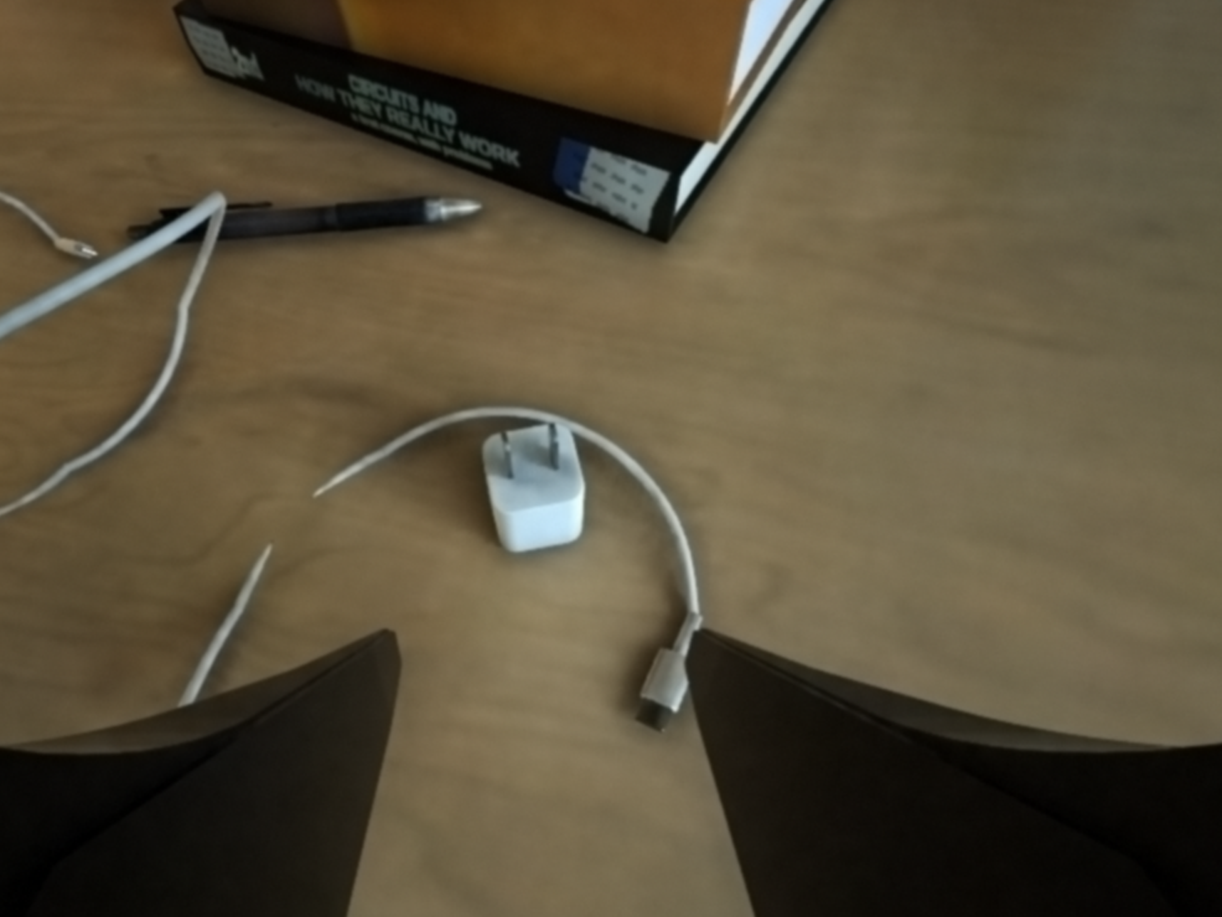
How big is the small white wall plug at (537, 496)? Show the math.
Actual size ≈ 3.6 cm
Opposite edges: (525, 427), (547, 546)
Size in the image = √((547 − 525)² + (546 − 427)²) = 121 px
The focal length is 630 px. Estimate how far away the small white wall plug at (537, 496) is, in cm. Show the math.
Distance from the camera = focal length × actual size / size in the image = 630 × 3.6 / 121 = 18.7 cm
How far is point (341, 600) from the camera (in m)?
0.192
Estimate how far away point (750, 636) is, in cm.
18.0
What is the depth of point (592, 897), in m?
0.155
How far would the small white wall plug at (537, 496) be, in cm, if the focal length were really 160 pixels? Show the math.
Distance from the camera = focal length × actual size / size in the image = 160 × 3.6 / 121 = 4.8 cm
